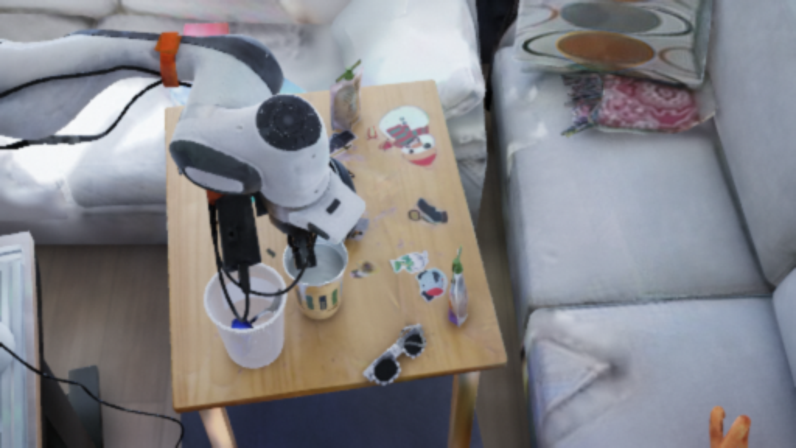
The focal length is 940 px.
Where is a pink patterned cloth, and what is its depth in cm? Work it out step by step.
Position in the image: (633, 100)
Endpoints: (564, 105), (716, 99)
Size in the image = sqrt((716 - 564)^2 + (105 - 99)^2) = 152 px
True size: about 38.4 cm
Distance = focal length * true size / size in the image = 940 * 38.4 / 152 = 237.5 cm
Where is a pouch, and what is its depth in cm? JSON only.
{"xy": [454, 311], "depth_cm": 144.8}
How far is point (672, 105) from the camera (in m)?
2.424
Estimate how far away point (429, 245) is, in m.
1.561
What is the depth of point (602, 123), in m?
2.383
